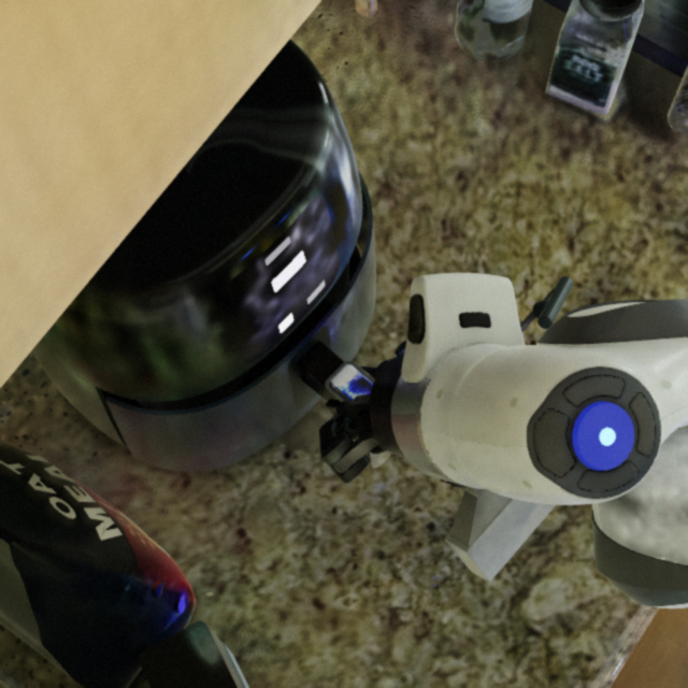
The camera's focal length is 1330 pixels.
Query: Which is nearer to us in this shot, point <217, 345> or point <570, 536>?
Result: Point <217, 345>.
Query: Which is nearer to us in this shot, point <90, 479> or point <202, 657>?
Result: Point <202, 657>.
Query: Which is nearer to us in this shot, point <223, 415> or the small container near <577, 53>?
Result: Point <223, 415>.
Query: How far into the scene is point <312, 455>, counting from the camera in centimeters?
Result: Roughly 113.5 centimetres.
